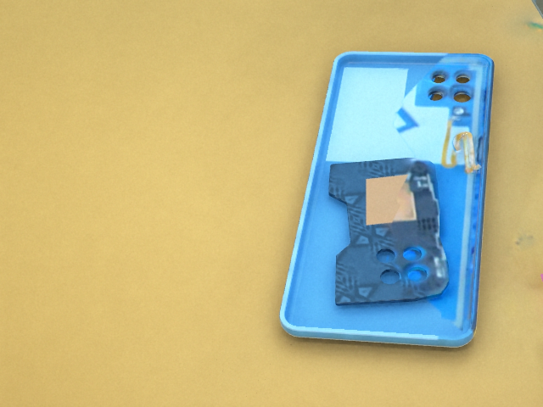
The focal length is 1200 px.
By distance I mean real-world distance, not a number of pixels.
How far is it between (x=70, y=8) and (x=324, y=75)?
0.147 meters

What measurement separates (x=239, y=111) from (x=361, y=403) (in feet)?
0.557

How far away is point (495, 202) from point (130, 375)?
0.530 feet

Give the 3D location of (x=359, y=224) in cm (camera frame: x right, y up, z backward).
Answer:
(3.5, -0.8, -47.1)

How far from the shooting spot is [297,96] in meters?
0.544

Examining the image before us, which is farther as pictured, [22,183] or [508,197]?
[22,183]

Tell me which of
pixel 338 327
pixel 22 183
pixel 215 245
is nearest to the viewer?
pixel 338 327

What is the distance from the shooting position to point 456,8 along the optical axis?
1.894 ft

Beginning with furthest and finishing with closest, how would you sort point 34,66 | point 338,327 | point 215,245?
point 34,66, point 215,245, point 338,327

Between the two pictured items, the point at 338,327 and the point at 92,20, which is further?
the point at 92,20

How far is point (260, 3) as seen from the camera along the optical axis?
1.962ft

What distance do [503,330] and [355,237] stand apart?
68 mm

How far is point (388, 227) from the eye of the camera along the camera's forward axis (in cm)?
46.8

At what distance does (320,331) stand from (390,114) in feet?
0.415

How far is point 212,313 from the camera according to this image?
459 mm

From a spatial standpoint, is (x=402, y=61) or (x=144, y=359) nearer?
(x=144, y=359)

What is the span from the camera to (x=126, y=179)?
1.699 ft

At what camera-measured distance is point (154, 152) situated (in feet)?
1.733

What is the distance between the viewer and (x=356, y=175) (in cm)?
49.1

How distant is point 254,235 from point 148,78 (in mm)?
119

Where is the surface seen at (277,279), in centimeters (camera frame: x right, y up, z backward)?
(0.2, -3.0, -46.7)

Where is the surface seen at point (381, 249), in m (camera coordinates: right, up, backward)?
(0.042, -0.018, -0.461)

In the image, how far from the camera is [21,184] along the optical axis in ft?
1.716
